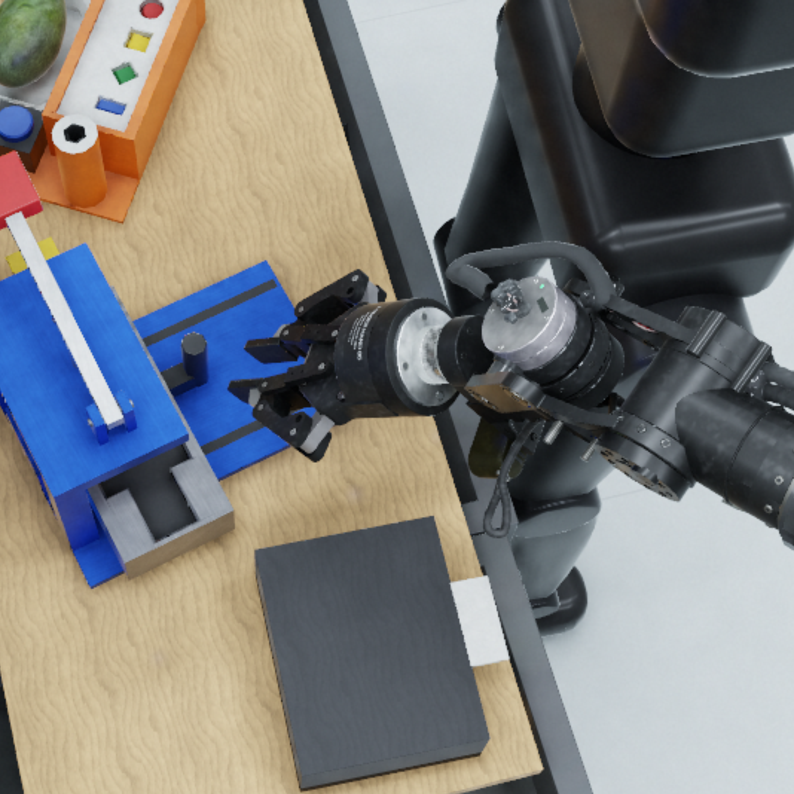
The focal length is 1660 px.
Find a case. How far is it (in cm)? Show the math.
Position in the image: (326, 601)
Edge pixels: (364, 529), (413, 769)
Apparent size = √((413 − 364)² + (769 − 529)²) = 245 px
Actual size ≈ 16.7 cm
Depth = focal length × actual size ÷ apparent size = 1660 × 16.7 ÷ 245 = 113.2 cm
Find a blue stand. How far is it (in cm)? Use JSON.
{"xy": [84, 391], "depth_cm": 113.1}
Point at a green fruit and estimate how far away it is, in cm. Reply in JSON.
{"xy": [17, 48], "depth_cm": 131.5}
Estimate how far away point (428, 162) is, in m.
2.367
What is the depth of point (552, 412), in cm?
93.8
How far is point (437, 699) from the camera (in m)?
1.114
